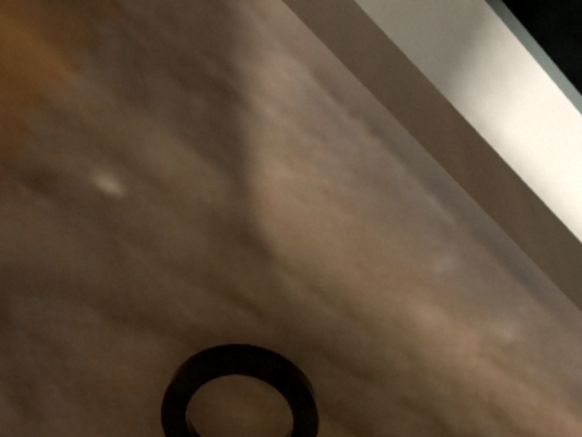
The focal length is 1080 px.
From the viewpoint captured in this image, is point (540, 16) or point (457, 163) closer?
point (457, 163)

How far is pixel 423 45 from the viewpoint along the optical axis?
89.5 centimetres

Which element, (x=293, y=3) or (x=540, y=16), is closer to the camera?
(x=293, y=3)

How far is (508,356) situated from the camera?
13.2cm

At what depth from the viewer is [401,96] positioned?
0.429 ft

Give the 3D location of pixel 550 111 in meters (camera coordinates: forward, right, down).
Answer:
(0.915, 0.217, -0.090)

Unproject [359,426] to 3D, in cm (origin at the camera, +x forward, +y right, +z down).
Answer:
(13.8, 0.9, 2.6)

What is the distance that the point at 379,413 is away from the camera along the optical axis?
13.7 cm

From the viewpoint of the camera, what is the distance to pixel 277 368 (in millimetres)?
132

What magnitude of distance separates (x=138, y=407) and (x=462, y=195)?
0.049 meters

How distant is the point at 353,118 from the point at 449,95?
2.648 ft

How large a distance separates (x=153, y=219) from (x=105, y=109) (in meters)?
0.014

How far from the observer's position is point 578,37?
88.1cm

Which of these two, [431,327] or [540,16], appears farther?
[540,16]

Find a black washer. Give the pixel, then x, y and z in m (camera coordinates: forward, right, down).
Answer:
(305,398), at (0.133, 0.002, 0.022)

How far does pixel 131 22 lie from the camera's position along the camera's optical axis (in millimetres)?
117

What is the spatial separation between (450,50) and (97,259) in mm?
795

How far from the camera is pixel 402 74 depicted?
0.463 ft
